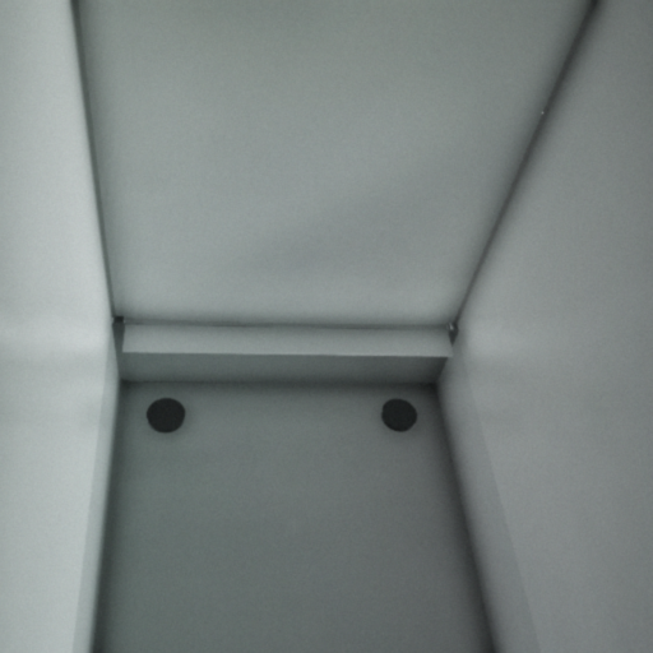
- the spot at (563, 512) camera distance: 166mm
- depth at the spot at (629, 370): 141mm
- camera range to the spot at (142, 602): 195mm
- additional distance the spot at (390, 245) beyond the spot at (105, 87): 46mm
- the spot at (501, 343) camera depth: 201mm
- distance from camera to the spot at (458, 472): 233mm
